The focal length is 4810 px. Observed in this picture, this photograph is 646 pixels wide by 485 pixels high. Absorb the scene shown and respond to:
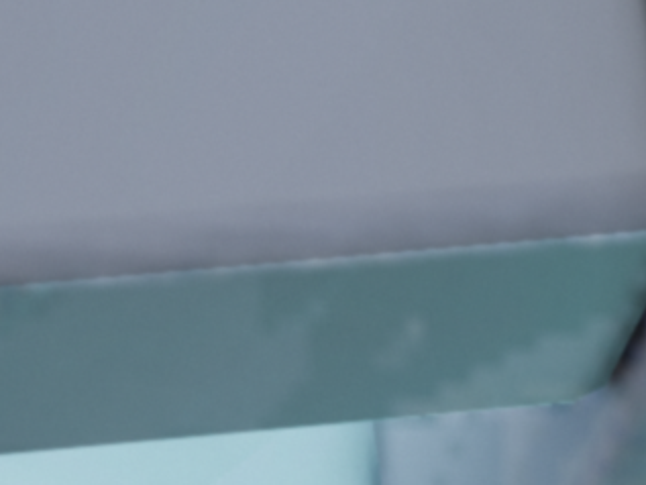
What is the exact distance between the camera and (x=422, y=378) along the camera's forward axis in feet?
1.592

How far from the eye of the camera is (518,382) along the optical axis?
1.610 feet

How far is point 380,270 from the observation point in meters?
0.452

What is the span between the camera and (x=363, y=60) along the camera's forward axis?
45.0 centimetres

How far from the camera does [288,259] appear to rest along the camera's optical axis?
17.56 inches

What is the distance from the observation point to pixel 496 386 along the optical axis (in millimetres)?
491

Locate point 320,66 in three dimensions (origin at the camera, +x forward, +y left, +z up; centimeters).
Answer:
(44.9, 0.0, 1.6)

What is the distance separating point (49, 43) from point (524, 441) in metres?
0.123

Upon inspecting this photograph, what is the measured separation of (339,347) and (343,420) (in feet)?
0.080

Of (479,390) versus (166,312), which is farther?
(479,390)

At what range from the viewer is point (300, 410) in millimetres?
490

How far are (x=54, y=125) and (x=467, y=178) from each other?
0.039 metres

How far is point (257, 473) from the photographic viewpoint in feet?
2.178

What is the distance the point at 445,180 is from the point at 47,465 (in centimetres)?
22.3

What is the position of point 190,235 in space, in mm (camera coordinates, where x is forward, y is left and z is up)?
(443, 12, 1)

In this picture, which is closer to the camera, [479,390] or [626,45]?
[626,45]

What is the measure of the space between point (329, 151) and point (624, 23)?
0.103ft

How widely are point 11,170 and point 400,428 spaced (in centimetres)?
20.5

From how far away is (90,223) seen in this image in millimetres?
441

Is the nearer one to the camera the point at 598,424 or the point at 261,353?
the point at 261,353

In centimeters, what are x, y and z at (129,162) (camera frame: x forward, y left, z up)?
(44.3, 1.8, 0.7)
